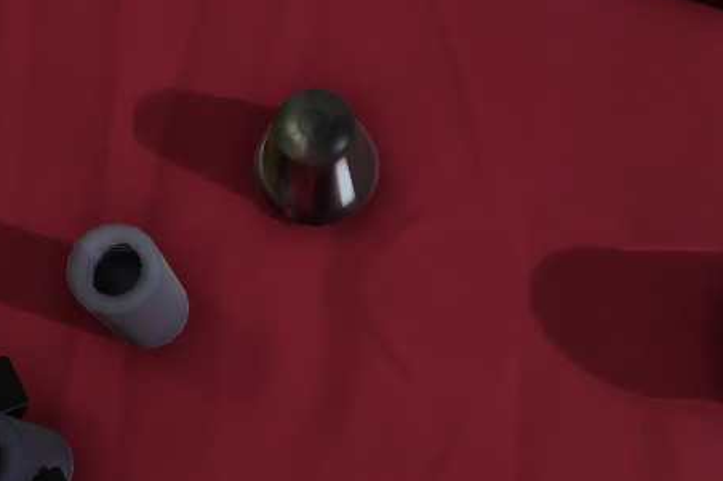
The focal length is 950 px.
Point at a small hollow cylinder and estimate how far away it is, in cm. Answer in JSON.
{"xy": [155, 302], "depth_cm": 12.4}
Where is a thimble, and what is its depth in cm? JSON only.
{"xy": [304, 170], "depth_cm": 13.4}
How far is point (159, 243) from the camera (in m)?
0.148
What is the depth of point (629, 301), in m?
0.145
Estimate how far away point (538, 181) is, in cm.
14.9
